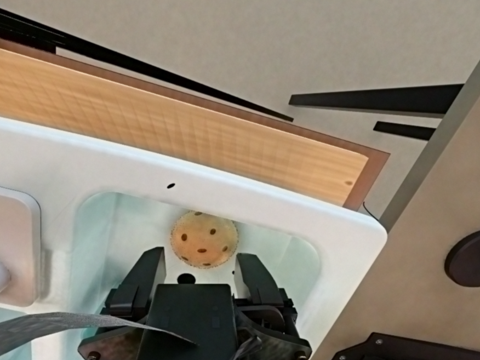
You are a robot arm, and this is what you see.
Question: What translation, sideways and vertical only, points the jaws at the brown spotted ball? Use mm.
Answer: right by 7 millimeters, up by 4 millimeters

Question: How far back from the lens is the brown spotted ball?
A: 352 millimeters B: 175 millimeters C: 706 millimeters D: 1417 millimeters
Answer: B

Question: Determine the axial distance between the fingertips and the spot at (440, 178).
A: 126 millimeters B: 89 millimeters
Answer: B

